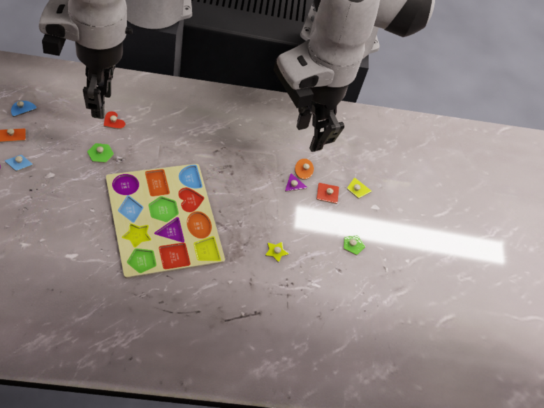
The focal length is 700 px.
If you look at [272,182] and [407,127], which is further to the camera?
[407,127]

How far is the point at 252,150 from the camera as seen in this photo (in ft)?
4.636

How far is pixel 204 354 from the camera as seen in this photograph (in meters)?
1.147

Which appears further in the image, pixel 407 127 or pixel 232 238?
pixel 407 127

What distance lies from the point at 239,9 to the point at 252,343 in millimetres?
962

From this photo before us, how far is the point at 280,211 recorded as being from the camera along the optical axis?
1.337 m

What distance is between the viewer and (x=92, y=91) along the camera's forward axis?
1.133 metres

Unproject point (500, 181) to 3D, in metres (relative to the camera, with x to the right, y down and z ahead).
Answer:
(0.478, -0.047, 1.473)

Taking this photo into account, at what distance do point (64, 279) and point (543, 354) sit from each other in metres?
0.845

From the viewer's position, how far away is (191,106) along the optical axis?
145.5 cm

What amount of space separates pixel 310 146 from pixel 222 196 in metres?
0.204

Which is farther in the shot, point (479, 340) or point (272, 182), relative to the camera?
point (272, 182)

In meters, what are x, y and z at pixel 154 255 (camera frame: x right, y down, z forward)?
(-0.207, 0.090, 1.232)

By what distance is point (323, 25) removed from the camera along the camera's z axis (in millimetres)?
1042

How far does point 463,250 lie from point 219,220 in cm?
47.2

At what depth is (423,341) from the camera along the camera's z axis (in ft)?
4.024

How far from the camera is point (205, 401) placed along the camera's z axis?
110.4 cm
